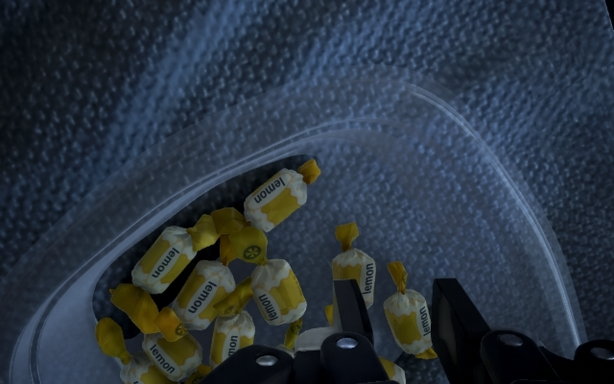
Q: Estimate the distance from the camera to the sweet at <159, 256>. (in cm) Just the number.
A: 19.6
Q: Estimate the distance from the camera to point <312, 35>. (in cm) Just the number.
A: 19.8
Q: Estimate the distance from the camera to point <308, 182>. (in cm) Just the number.
A: 20.1
Q: Estimate the distance from the camera to point <597, 141>. (in cm) Just the number.
A: 22.7
Q: Estimate the distance from the camera to point <581, 373>. (in cm) Just the number.
A: 11.8
